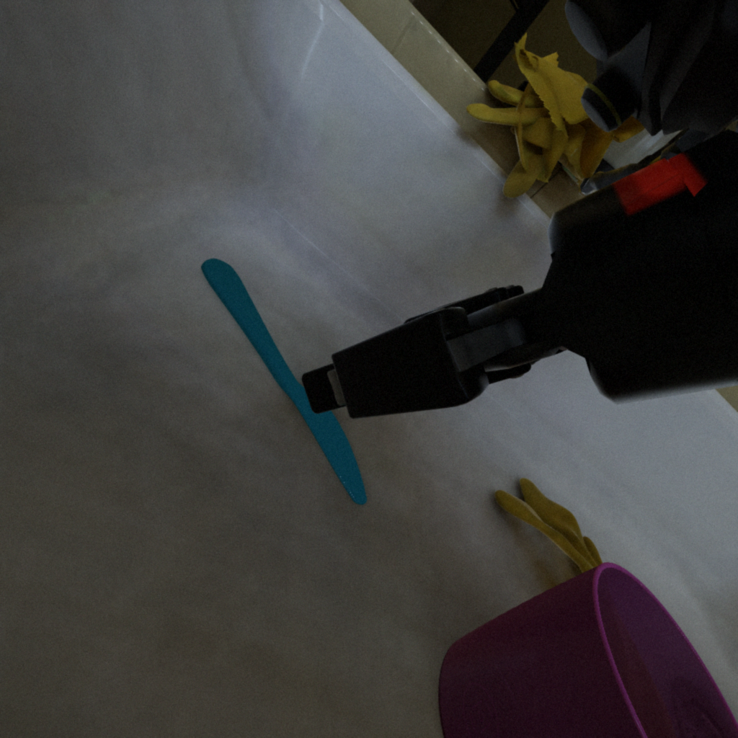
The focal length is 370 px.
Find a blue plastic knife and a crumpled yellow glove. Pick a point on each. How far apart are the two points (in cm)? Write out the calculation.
Blue plastic knife: pixel (219, 279), depth ≈ 22.2 cm
Crumpled yellow glove: pixel (550, 139), depth ≈ 26.1 cm
Gap in the image plane ≈ 24.6 cm
Depth gap = 26.1 − 22.2 = 3.9 cm
Straight-line distance = √(gap in the image plane² + depth gap²) = √(24.6² + 3.9²) = 24.9 cm
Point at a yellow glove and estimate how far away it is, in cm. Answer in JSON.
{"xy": [561, 530], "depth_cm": 26.8}
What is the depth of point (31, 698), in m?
0.09
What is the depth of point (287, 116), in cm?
27.2
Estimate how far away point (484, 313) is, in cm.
11.9
